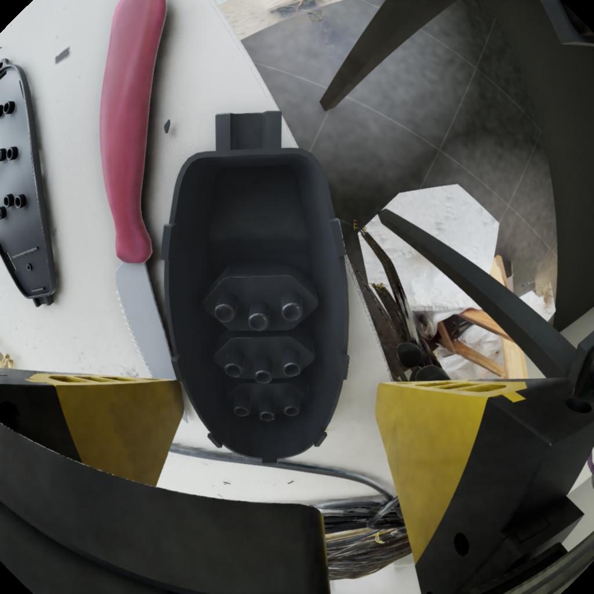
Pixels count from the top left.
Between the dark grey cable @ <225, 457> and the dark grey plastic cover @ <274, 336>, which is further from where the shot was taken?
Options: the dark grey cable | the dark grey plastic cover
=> the dark grey cable
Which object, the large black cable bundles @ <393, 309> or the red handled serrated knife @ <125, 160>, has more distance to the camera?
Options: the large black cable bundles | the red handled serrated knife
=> the large black cable bundles
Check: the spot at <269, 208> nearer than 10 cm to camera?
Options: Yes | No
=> Yes
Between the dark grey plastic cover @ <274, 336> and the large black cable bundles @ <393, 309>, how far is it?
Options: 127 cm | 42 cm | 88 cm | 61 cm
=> 88 cm
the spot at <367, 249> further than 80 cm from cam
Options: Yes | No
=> Yes
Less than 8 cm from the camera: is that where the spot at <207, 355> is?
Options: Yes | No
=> No
